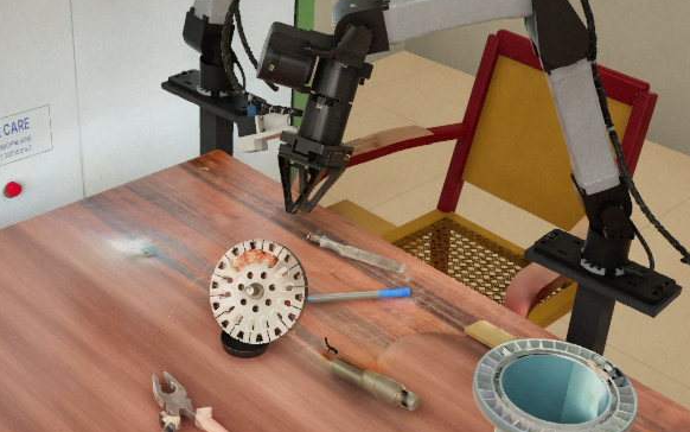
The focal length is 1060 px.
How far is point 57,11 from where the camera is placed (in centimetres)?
186.8

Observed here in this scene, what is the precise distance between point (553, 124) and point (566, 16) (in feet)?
2.540

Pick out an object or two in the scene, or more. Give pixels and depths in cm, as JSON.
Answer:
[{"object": "grey metal chisel", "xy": [365, 256], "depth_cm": 150.0}, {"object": "pliers", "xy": [180, 404], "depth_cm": 119.1}, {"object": "blue marker pen", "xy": [339, 297], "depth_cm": 140.1}, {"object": "slotted disc", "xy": [255, 293], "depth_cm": 128.4}]

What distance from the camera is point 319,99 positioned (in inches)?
51.87

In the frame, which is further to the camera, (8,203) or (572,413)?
(8,203)

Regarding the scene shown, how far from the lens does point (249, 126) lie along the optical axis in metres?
1.371

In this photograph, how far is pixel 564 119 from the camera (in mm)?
1361

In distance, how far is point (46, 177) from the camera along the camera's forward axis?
78.40 inches

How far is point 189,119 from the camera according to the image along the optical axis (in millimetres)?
2211

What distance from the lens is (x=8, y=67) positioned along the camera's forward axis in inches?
72.35

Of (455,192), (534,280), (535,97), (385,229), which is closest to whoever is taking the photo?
(534,280)

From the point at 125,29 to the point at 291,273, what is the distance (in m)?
0.896

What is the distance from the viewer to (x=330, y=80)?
131.1cm

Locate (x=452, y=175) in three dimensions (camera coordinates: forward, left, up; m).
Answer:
(2.183, -0.222, 0.085)

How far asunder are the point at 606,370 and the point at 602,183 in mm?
414

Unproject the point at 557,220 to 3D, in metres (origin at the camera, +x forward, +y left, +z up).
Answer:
(2.045, -0.413, -0.008)

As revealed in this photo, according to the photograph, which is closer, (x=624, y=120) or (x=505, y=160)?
(x=624, y=120)

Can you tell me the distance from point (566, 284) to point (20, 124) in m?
1.053
